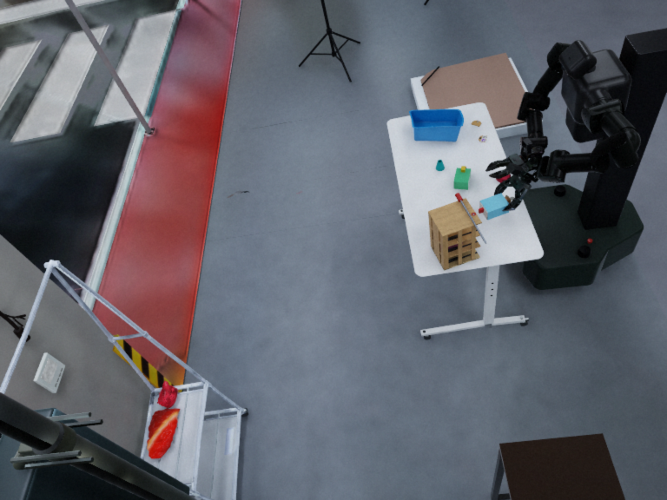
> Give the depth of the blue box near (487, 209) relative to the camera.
The blue box near (487, 209) sits about 228 centimeters away.
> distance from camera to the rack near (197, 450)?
The rack near (197, 450) sits about 244 centimeters away.
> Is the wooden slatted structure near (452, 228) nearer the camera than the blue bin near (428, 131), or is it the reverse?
The wooden slatted structure is closer.
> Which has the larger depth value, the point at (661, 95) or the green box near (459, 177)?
I think the green box near (459, 177).
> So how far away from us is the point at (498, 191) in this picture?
I'd say 231 centimeters.
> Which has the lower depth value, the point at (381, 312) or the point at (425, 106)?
Going with the point at (381, 312).
